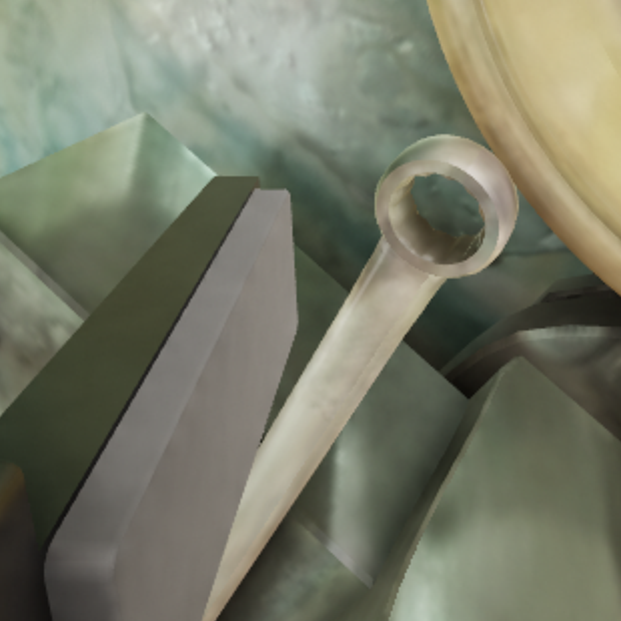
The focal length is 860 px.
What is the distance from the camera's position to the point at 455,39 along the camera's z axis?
7.61 inches

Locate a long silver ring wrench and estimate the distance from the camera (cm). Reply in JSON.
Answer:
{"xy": [331, 401], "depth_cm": 15.8}

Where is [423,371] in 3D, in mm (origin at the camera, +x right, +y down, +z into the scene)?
(31, 15, 235)

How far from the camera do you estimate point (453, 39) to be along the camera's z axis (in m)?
0.193

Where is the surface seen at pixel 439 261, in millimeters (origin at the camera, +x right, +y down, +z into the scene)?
(21, -8, 135)

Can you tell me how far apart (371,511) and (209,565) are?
15.0 cm

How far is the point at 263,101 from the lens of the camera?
27.5 cm

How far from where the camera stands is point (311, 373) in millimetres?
157

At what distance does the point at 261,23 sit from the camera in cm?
26.0

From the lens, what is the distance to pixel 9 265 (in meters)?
0.204

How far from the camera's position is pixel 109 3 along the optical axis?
288 millimetres

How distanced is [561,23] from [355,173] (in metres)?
0.097

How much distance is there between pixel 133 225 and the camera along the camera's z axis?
22.0cm
